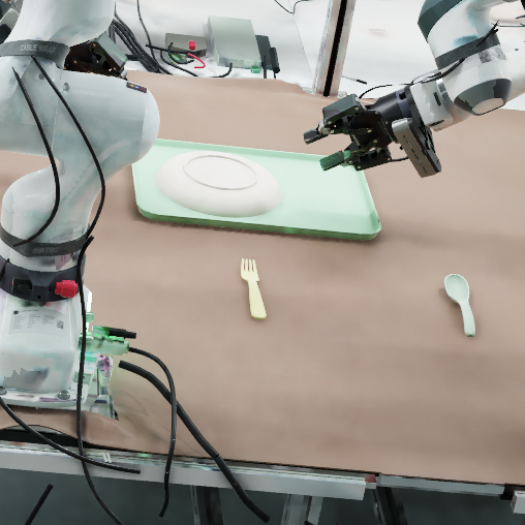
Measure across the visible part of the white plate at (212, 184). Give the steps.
Actual size ~ 19.5 cm
Edges: (157, 173), (280, 194)
Size in pixels = sqrt((280 - 157)**2 + (194 - 173)**2) = 125 px
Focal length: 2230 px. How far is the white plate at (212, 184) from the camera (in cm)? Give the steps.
Distance = focal length * actual size / size in pixels = 2230 * 19.5 / 125 = 347.9 cm
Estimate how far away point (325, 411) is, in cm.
294.2
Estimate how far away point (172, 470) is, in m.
2.786
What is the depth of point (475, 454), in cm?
290.4
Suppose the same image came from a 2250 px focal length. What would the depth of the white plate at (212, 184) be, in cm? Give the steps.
Distance = focal length * actual size / size in pixels = 2250 * 19.5 / 125 = 351.0 cm
